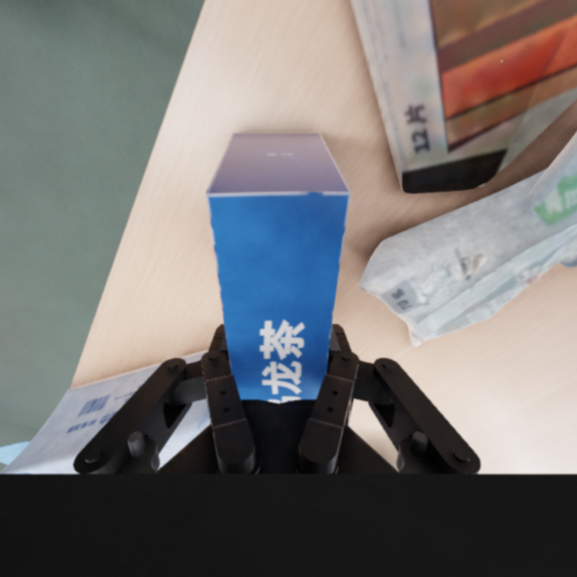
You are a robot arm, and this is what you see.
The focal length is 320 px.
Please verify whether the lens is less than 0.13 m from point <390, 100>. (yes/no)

No

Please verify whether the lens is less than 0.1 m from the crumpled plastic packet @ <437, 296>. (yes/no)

No

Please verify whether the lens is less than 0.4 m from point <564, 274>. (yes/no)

Yes

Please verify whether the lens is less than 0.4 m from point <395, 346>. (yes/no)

Yes

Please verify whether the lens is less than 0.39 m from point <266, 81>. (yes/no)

Yes

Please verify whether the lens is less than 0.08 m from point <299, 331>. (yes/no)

No

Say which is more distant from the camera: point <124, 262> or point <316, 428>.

Point <124, 262>

